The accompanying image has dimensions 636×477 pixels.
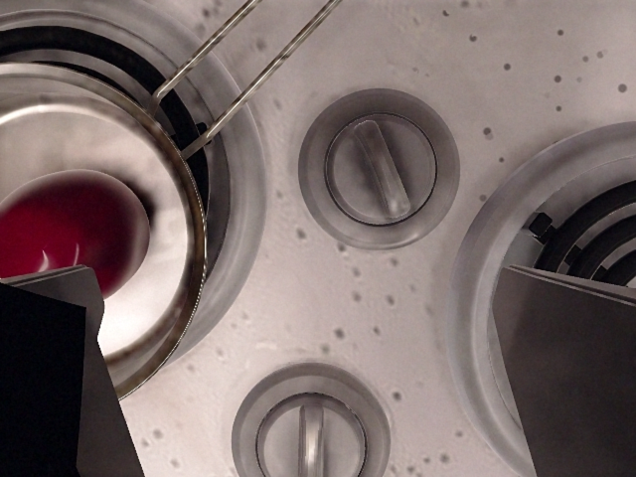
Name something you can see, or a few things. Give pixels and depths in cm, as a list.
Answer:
- stove knob (400,160): 23.1 cm

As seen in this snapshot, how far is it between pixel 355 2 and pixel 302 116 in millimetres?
41

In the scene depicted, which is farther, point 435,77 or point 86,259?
point 435,77

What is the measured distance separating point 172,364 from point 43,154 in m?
0.080

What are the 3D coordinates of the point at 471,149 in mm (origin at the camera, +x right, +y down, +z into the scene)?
(51, -30, 243)

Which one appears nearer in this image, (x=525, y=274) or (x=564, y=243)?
(x=525, y=274)

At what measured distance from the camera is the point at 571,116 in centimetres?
24.3

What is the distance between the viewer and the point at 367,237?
23.8 cm

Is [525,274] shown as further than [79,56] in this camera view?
No

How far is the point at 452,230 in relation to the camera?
0.244 m

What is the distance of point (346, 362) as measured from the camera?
24.7cm

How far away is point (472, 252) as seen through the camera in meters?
0.236

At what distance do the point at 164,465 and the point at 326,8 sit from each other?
0.159 m

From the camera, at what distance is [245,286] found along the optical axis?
245 mm

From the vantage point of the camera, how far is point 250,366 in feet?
0.808

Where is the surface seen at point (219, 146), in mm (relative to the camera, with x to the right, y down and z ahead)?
(-32, -30, 237)

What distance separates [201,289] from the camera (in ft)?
0.639

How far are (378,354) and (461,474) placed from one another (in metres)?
0.051
